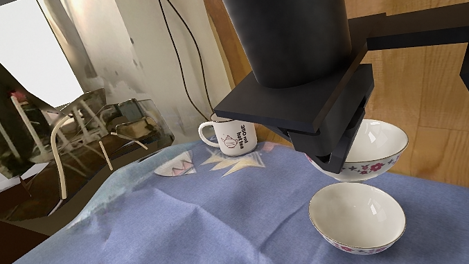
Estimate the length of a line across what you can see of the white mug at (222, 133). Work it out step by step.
Physical span ≈ 12.4 cm
Opposite edges: (198, 127), (256, 143)
Span in pixels = √((256 - 198)² + (143 - 127)²) = 60 px
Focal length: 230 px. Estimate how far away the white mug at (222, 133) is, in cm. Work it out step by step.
Distance = focal length · physical span / span in pixels = 230 · 12.4 / 60 = 47.5 cm
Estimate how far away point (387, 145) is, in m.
0.222
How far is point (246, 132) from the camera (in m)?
0.462
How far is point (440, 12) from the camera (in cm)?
9.1
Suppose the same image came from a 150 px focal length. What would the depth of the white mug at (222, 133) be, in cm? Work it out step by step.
Distance = focal length · physical span / span in pixels = 150 · 12.4 / 60 = 31.0 cm
